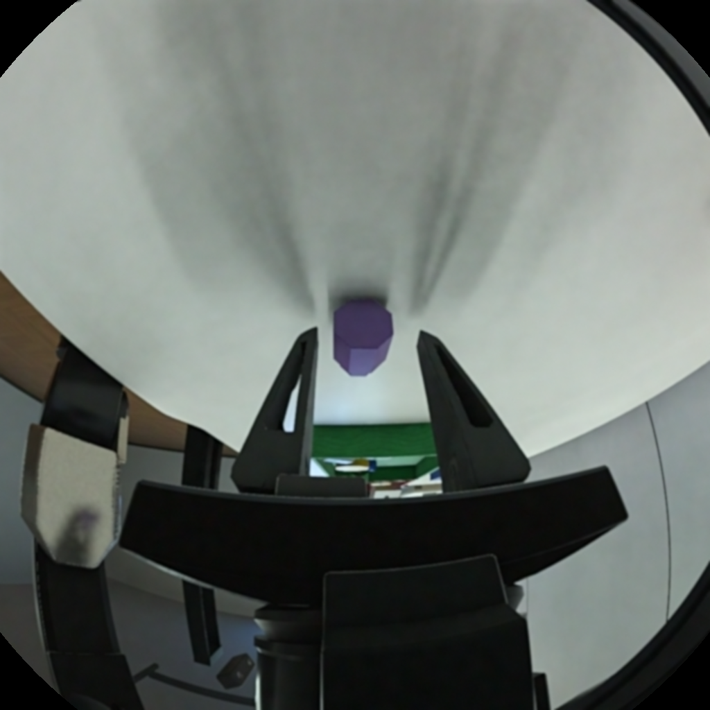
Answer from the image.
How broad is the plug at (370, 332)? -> roughly 0.023 metres
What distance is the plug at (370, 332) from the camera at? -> roughly 0.116 metres
